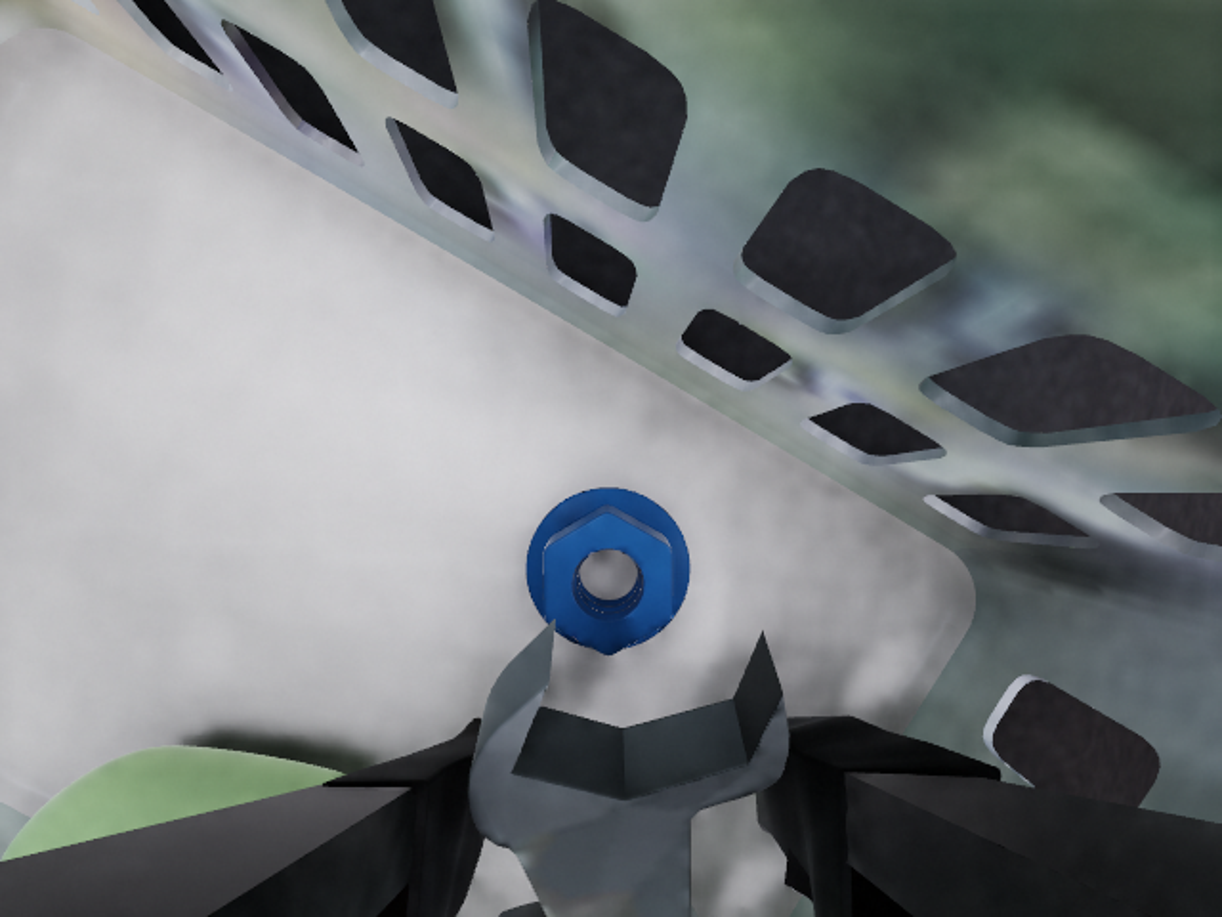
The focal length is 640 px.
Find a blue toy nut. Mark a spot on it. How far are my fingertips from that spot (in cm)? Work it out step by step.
Where the fingertips would meet: pixel (620, 758), depth ~ 8.8 cm
Blue toy nut: pixel (606, 520), depth ~ 11.6 cm
Forward = object depth - fingertip depth = 11.6 - 8.8 = 2.8 cm
Right of the fingertips ~ -0.2 cm
Down from the fingertips ~ -3.0 cm
Total distance = sqrt(forward**2 + right**2 + down**2) = sqrt(2.8**2 + (-0.2)**2 + (-3.0)**2) = 4.1 cm
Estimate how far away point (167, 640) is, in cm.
13.1
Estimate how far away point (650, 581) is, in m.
0.12
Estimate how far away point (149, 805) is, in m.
0.10
